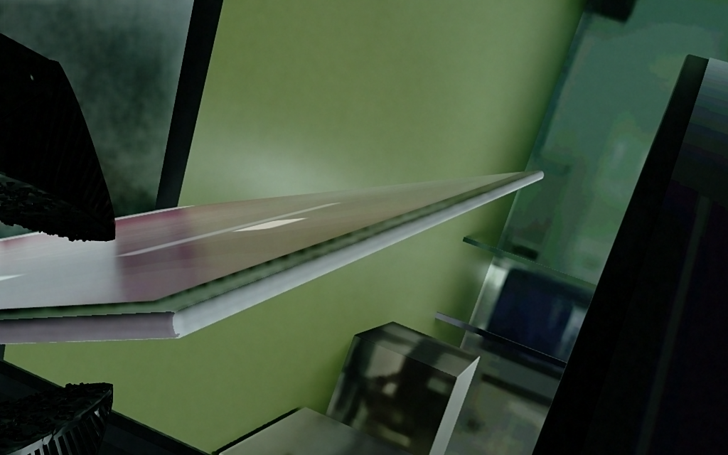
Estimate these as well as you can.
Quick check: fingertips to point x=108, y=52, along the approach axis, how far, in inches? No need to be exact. Point x=108, y=52: 9 in.
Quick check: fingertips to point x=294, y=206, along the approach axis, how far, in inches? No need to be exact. Point x=294, y=206: 7 in.
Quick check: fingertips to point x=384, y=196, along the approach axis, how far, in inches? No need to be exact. Point x=384, y=196: 7 in.
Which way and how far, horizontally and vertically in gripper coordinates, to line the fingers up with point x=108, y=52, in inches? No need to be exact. To line the gripper up with point x=108, y=52 in its own frame, it should move 4 in to the left and 5 in up.
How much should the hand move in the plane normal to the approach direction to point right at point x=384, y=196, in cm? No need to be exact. You'd move 5 cm to the right and 5 cm up.
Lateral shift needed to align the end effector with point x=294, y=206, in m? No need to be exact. It comes to 0.01 m to the right.
